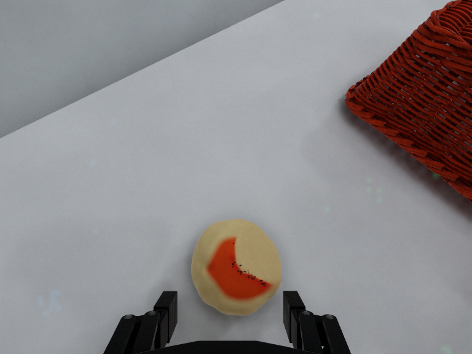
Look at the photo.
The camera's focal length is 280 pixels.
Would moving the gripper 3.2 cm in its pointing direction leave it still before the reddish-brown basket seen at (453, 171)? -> Yep
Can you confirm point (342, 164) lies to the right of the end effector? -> Yep
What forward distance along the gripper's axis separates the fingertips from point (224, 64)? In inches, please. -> 6.5 in
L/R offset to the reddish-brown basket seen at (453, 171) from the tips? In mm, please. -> 172 mm to the right
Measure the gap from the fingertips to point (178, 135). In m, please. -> 0.170 m
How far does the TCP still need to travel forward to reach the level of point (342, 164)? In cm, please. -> 9.8 cm
